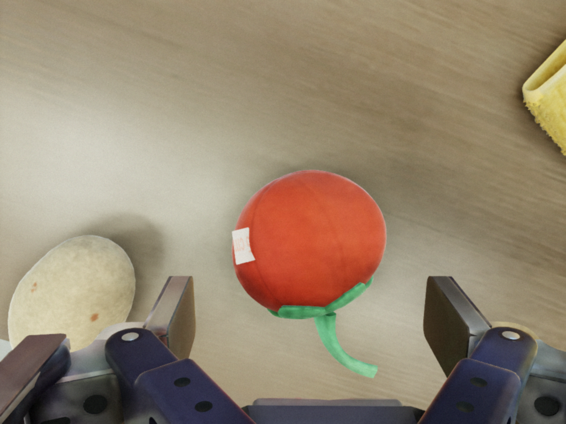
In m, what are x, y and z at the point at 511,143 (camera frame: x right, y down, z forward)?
(0.088, -0.027, 0.197)

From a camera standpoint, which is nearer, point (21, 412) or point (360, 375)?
point (21, 412)

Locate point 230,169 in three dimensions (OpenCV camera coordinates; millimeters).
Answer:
(-21, -16, 198)

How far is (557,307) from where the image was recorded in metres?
0.218

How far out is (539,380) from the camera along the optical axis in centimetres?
11.6

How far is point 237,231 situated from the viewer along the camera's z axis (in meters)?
0.162

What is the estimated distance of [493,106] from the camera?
0.192 metres

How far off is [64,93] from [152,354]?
0.390ft

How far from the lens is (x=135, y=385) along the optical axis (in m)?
0.102

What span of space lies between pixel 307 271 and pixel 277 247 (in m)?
0.012

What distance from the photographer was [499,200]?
0.203m

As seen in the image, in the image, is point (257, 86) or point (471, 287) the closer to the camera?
point (257, 86)

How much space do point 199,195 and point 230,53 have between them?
56mm

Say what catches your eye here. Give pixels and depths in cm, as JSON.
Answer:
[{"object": "red tomato", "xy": [281, 244], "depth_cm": 15.5}]

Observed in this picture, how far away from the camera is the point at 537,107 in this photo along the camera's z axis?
182 millimetres

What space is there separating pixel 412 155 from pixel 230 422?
0.456 ft

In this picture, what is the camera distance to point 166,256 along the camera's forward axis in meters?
0.209

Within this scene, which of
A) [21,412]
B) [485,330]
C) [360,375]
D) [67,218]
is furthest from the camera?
[360,375]
